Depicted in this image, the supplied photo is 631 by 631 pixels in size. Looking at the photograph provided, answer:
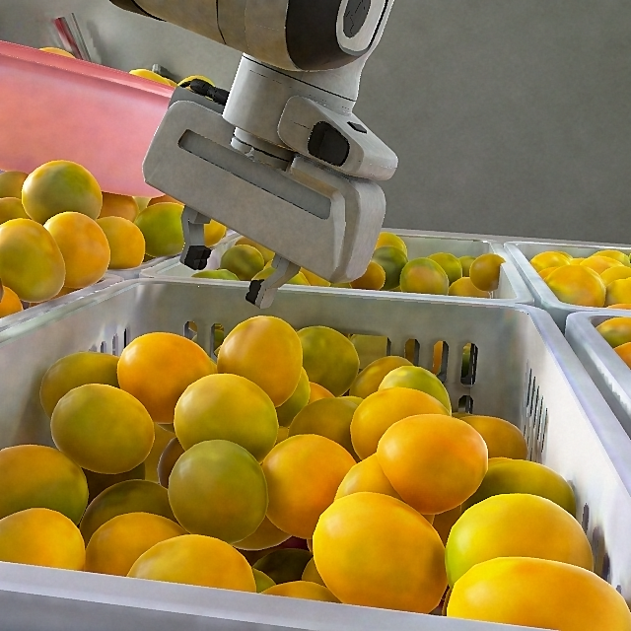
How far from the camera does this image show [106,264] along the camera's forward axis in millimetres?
665

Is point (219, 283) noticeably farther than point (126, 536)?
Yes

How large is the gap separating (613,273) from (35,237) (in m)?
0.609

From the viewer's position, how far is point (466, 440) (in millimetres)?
387

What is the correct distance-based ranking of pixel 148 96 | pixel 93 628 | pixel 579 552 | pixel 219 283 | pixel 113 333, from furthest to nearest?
pixel 148 96 → pixel 219 283 → pixel 113 333 → pixel 579 552 → pixel 93 628

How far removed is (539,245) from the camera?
1115 mm

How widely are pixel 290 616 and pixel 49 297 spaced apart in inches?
16.91

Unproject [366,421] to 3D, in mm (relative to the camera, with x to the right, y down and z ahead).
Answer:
(29, 61, 468)

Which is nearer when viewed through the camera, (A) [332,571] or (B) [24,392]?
(A) [332,571]

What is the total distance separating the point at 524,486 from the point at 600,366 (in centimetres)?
13.4

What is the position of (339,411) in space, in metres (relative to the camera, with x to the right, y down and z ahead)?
(0.015, 0.059, 0.501)

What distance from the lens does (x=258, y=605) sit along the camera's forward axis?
0.218m

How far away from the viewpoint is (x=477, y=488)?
15.50 inches

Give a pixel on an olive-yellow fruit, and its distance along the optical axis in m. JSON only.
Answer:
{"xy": [80, 416], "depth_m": 0.448}

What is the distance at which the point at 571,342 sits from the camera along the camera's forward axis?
59.9 centimetres

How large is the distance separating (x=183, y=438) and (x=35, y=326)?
0.135 meters

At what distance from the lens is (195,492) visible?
402 mm

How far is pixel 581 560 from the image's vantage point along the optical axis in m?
0.326
